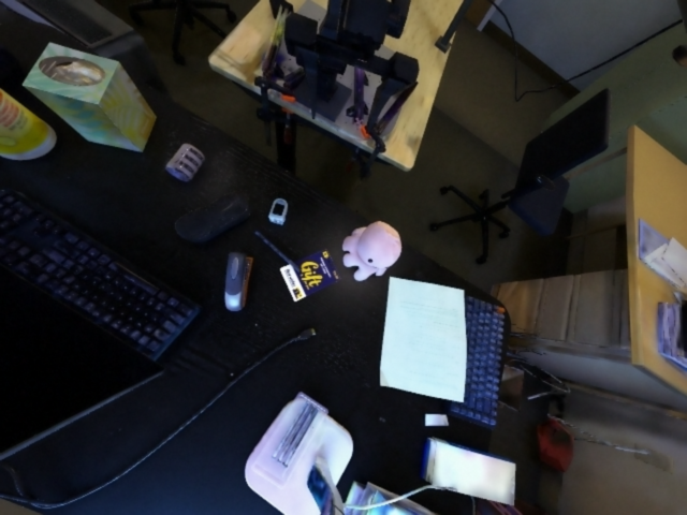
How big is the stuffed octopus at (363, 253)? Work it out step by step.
Physical size ≈ 15.6 cm
Endpoints: (343, 261), (400, 240)
Apparent size = √((400 - 343)² + (261 - 240)²) = 61 px
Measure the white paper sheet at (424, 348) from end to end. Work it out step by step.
Physical size ≈ 28.4 cm
Endpoints: (420, 393), (432, 283)
Apparent size = √((432 - 420)² + (393 - 283)²) = 111 px
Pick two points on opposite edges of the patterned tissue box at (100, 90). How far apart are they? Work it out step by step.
Physical size ≈ 17.4 cm
Endpoints: (70, 126), (122, 66)
Apparent size = √((122 - 70)² + (126 - 66)²) = 79 px
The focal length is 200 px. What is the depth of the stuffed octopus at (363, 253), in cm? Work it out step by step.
Depth = focal length × physical size / apparent size = 200 × 15.6 / 61 = 51.1 cm
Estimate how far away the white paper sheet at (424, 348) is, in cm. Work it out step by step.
Depth = focal length × physical size / apparent size = 200 × 28.4 / 111 = 51.2 cm
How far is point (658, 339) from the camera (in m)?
0.781
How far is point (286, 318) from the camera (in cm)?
49.6
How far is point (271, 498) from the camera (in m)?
0.399
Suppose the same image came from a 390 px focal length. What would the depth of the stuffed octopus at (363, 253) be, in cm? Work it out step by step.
Depth = focal length × physical size / apparent size = 390 × 15.6 / 61 = 99.7 cm
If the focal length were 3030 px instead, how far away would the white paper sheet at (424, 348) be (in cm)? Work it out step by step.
Depth = focal length × physical size / apparent size = 3030 × 28.4 / 111 = 775.2 cm
